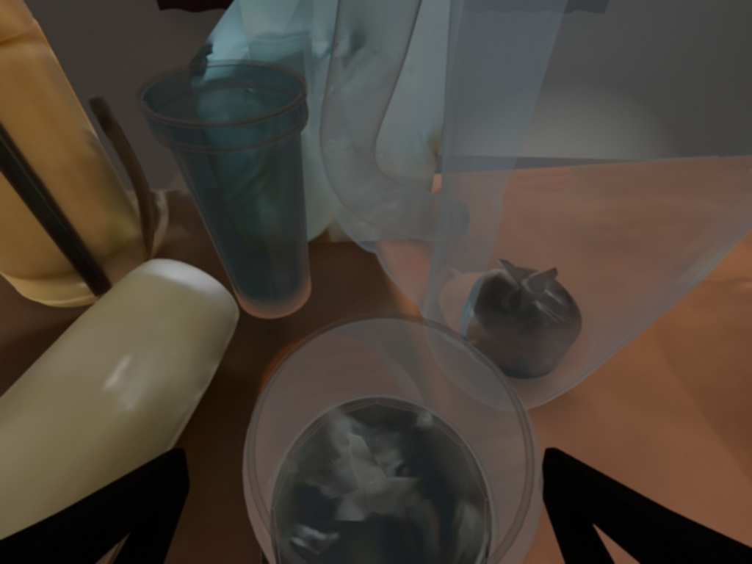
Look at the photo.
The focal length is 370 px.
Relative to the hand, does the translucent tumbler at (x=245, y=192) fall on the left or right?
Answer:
left
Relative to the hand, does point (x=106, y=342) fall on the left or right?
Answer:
left
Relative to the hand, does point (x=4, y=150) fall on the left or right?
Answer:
left
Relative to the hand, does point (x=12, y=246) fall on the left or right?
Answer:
left
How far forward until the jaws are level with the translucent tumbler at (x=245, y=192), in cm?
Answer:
about 9.2 cm
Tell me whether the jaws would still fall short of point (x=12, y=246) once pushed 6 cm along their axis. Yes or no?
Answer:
yes
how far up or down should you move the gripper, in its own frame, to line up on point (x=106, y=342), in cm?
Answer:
up by 1.1 cm
